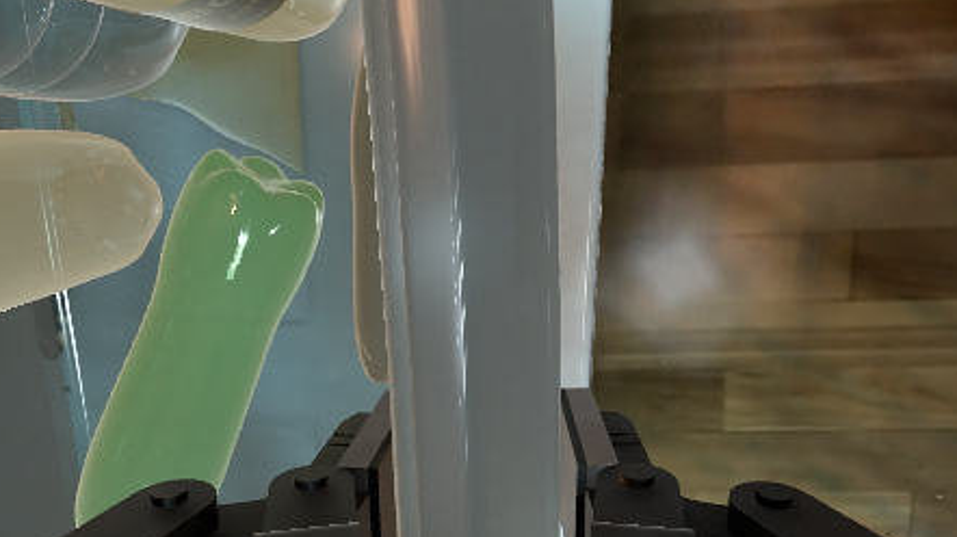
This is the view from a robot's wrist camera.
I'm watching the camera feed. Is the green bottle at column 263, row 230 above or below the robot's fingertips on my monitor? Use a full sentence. In the image, the green bottle at column 263, row 230 is above the robot's fingertips.
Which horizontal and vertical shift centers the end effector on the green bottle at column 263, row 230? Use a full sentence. Aligning the claw with the green bottle at column 263, row 230 in the gripper's own frame takes 8.5 centimetres left and 1.7 centimetres up.
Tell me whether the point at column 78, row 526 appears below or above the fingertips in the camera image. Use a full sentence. In the camera image, the point at column 78, row 526 is below the fingertips.
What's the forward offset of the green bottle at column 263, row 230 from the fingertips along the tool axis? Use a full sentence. The approach depth from the fingertips to the green bottle at column 263, row 230 is about 15.4 centimetres.
